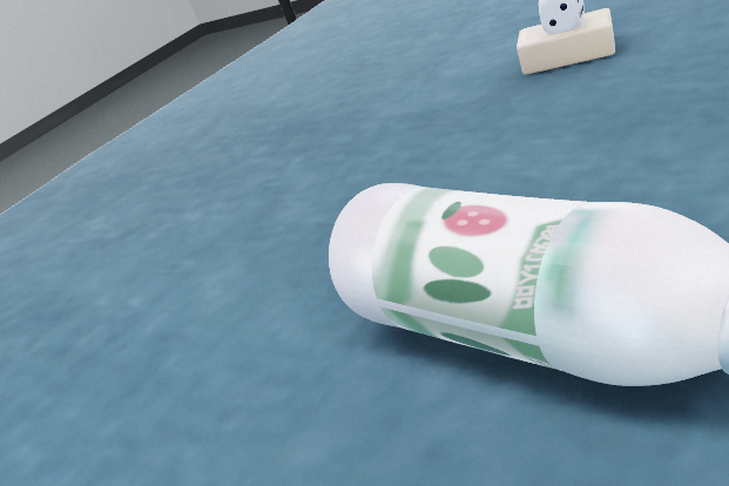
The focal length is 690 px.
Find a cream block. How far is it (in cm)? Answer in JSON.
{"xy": [562, 52], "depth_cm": 31.4}
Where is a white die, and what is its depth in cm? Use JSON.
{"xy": [564, 8], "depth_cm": 30.4}
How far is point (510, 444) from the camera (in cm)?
15.4
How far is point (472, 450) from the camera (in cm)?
15.7
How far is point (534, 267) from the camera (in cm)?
14.2
